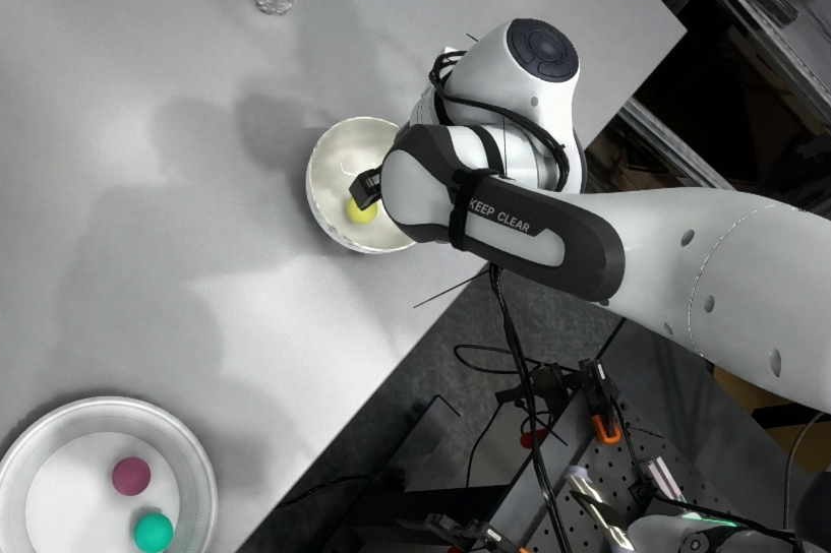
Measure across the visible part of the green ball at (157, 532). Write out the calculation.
Real span ≈ 3.9 cm
Opposite edges: (133, 532), (172, 532)
Span in pixels = 172 - 133 = 39 px
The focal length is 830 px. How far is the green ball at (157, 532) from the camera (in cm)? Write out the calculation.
Distance from the camera = focal length · real span / span in pixels = 830 · 3.9 / 39 = 83.0 cm
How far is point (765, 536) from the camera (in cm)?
84.0
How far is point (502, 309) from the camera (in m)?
0.655
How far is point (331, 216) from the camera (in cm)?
105.4
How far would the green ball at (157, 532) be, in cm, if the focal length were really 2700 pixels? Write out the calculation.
Distance from the camera = focal length · real span / span in pixels = 2700 · 3.9 / 39 = 270.0 cm
